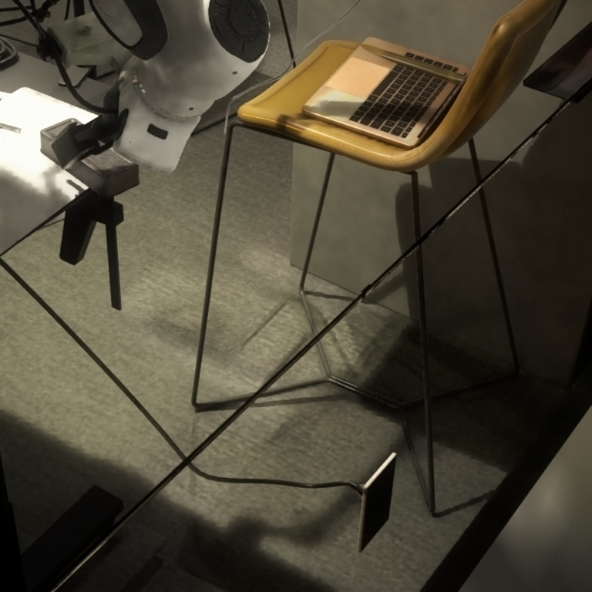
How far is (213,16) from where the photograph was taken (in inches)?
39.68

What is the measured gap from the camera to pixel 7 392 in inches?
96.31

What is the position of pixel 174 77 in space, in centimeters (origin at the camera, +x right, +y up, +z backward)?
(-11.3, 20.3, -106.3)

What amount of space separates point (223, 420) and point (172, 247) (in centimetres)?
62.3

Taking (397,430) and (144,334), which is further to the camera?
(144,334)

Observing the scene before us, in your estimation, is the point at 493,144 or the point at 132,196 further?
the point at 132,196

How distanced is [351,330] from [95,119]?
147.8 cm

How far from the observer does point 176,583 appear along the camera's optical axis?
2077mm

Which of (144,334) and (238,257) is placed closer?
(144,334)

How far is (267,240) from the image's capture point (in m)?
2.898

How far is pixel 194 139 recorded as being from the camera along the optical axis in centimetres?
326.3

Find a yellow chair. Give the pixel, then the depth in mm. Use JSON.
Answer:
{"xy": [469, 104], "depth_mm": 1708}

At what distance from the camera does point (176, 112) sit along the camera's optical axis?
1112mm

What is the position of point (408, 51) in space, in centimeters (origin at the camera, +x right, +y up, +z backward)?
(20.8, 45.1, -210.5)

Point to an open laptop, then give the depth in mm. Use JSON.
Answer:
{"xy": [367, 85], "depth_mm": 1996}

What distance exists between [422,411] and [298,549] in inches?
18.09

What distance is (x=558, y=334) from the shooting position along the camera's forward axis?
243.3 centimetres

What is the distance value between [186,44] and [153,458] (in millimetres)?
1411

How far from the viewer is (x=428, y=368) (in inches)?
80.34
